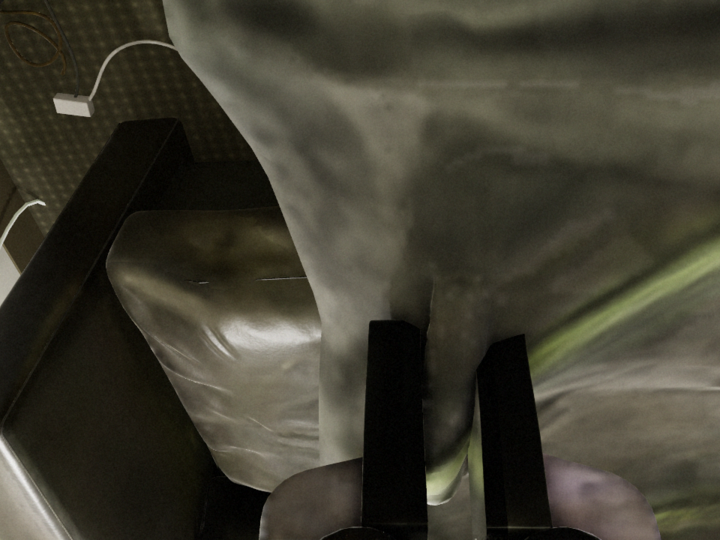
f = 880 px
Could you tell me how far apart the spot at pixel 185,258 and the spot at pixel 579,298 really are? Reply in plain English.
About 1.020 meters, straight-line.
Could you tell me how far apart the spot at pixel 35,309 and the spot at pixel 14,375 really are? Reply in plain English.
About 0.106 meters, straight-line.
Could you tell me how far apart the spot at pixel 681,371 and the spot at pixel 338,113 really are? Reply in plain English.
About 0.075 meters, straight-line.
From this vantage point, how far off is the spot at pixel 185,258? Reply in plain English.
It's roughly 1.109 meters from the lens.
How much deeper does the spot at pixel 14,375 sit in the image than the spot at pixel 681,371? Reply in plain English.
About 0.892 meters.
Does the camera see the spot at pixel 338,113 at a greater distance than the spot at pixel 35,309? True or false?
false
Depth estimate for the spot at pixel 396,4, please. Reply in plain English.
Roughly 0.104 meters from the viewpoint.
